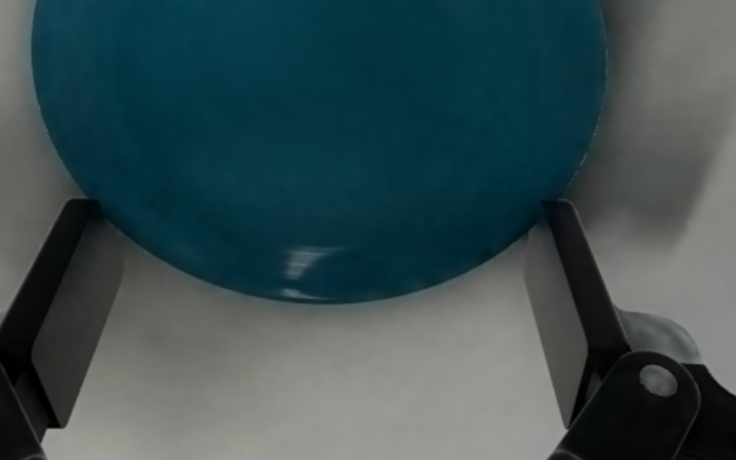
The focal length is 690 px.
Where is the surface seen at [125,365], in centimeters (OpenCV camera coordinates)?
(-6.3, 3.4, 18.4)

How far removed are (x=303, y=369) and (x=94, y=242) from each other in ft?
0.24

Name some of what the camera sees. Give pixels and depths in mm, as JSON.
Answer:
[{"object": "blue plate", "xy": [386, 100], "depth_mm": 125}]

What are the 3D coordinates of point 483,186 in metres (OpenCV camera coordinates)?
(0.023, -0.009, 0.138)

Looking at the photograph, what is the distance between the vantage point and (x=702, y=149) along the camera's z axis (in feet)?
0.46

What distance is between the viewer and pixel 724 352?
18.2cm

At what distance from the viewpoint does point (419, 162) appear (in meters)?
0.14

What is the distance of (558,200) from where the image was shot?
13.4 cm

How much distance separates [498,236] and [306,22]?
0.191 feet

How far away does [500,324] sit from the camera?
0.17 metres

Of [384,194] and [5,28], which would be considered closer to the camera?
[5,28]

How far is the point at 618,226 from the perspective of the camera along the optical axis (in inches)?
6.00

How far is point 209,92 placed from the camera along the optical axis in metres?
0.12

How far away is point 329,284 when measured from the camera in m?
0.15

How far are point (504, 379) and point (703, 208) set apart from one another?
6.9 cm

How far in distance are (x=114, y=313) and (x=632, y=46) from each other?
0.427 ft
